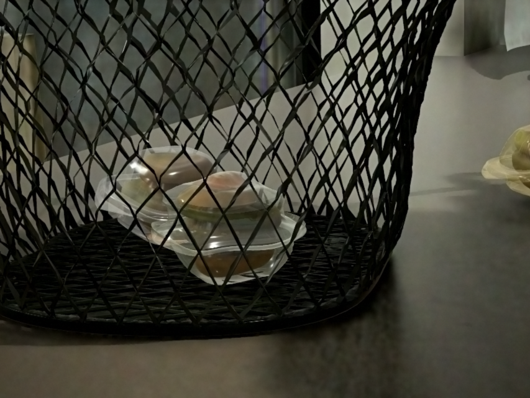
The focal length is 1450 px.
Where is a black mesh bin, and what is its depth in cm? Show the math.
Pixel: (322, 300)
Edges: (228, 8), (228, 335)
Size in the image = 335 - 8 = 327 px
True size ≈ 8.6 cm
Depth = focal length × true size / size in the image = 1450 × 8.6 / 327 = 38.1 cm
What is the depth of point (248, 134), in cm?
74.5
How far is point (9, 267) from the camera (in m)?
0.444
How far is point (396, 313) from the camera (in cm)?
40.1
